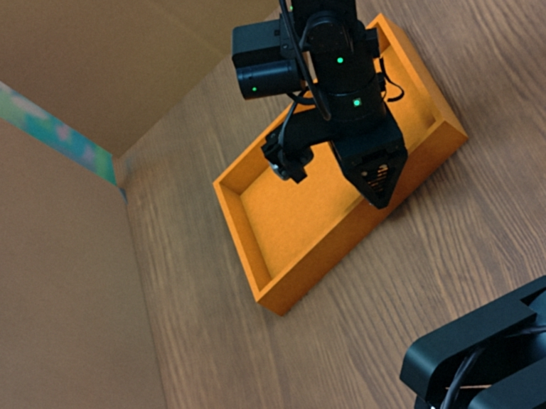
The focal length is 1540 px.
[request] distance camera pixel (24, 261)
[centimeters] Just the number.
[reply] 170
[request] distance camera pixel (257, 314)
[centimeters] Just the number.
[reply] 168
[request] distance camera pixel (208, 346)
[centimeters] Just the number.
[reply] 172
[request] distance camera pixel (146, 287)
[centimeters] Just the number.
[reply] 186
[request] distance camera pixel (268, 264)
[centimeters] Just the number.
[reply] 170
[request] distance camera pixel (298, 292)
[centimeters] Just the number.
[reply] 163
